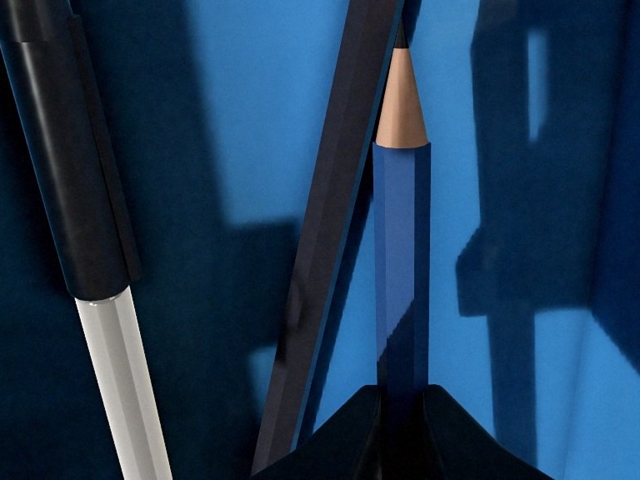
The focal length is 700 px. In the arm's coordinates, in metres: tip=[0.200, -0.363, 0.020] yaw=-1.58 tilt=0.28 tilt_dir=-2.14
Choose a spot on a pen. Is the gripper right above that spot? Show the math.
Pen: at (132, 419)
Going straight down, the gripper lands at: (371, 324)
Offset right in the image ≈ -0.044 m
Offset up in the image ≈ -0.006 m
Image right, in the arm's axes = (cos(yaw), sin(yaw)) = (cos(-1.58), sin(-1.58)) = (-0.009, -1.000)
Image up, in the arm's axes = (-sin(yaw), cos(yaw)) = (1.000, -0.009)
Move = offset right × image right + offset up × image up = -0.044 × (-0.009, -1.000) + (-0.006) × (1.000, -0.009) = (-0.006, 0.044) m
New position = tip + move = (0.200, -0.363) + (-0.006, 0.044) = (0.194, -0.319) m
Length of the move = √((-0.006)² + 0.044²) = 0.044 m
Lined up (within 0.02 m)? 0.044 ≥ 0.02, so no
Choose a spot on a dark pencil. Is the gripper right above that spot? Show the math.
Dark pencil: at (296, 347)
Going straight down, the gripper lands at: (371, 324)
Offset right in the image ≈ -0.015 m
Offset up in the image ≈ 0.003 m
Image right, in the arm's axes = (cos(yaw), sin(yaw)) = (cos(-1.58), sin(-1.58)) = (-0.009, -1.000)
Image up, in the arm's axes = (-sin(yaw), cos(yaw)) = (1.000, -0.009)
Move = offset right × image right + offset up × image up = -0.015 × (-0.009, -1.000) + 0.003 × (1.000, -0.009) = (0.003, 0.015) m
New position = tip + move = (0.200, -0.363) + (0.003, 0.015) = (0.203, -0.348) m
Length of the move = √(0.003² + 0.015²) = 0.015 m
Lined up (within 0.02 m)? 0.015 < 0.02, so yes
